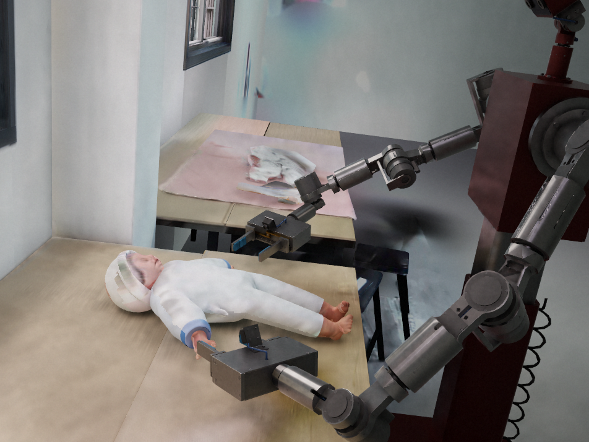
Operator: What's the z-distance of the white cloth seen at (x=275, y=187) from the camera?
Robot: About 2.30 meters.
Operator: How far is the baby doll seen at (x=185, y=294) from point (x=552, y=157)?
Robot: About 0.73 meters.
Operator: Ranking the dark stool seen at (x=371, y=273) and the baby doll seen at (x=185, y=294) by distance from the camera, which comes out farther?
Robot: The dark stool.
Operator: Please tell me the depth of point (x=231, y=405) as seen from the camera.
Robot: About 1.05 meters.
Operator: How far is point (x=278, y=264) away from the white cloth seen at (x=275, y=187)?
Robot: About 0.69 meters.
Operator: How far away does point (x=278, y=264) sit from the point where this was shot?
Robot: About 1.64 meters.
